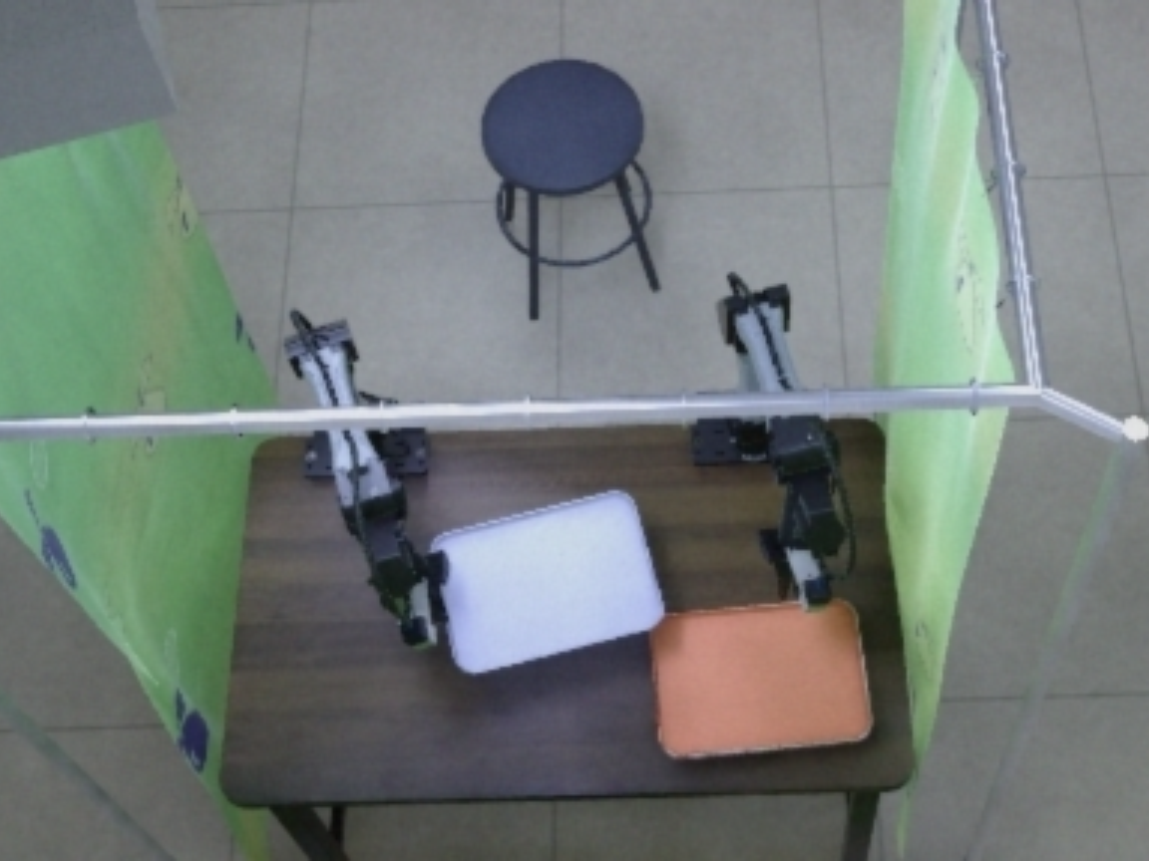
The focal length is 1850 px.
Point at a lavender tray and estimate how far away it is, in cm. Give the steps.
Pixel: (516, 587)
Edge pixels: (446, 607), (648, 556)
Size in pixels = √((648 − 446)² + (607 − 556)²) = 208 px
Real size ≈ 30.3 cm
Distance = focal length × real size ÷ size in pixels = 1850 × 30.3 ÷ 208 = 269.5 cm
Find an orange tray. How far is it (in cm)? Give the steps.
Pixel: (752, 656)
Edge pixels: (655, 686), (861, 667)
Size in pixels = √((861 − 655)² + (686 − 667)²) = 207 px
Real size ≈ 30.7 cm
Distance = focal length × real size ÷ size in pixels = 1850 × 30.7 ÷ 207 = 274.4 cm
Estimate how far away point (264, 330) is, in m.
3.980
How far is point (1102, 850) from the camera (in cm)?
337.0
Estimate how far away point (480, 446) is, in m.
2.981
